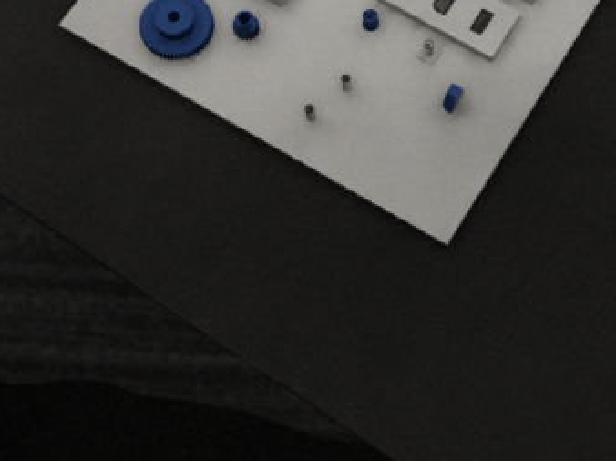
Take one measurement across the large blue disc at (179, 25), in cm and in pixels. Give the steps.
Actual size ≈ 6.4 cm
Edge pixels: (138, 25), (214, 25)
Apparent size = 214 - 138 = 76 px
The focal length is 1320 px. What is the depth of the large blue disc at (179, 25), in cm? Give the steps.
Distance from the camera = focal length · actual size / apparent size = 1320 · 6.4 / 76 = 111.2 cm
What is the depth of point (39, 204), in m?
1.07
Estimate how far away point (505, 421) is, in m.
1.02
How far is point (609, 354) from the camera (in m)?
1.04
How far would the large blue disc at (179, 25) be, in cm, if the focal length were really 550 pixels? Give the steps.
Distance from the camera = focal length · actual size / apparent size = 550 · 6.4 / 76 = 46.3 cm
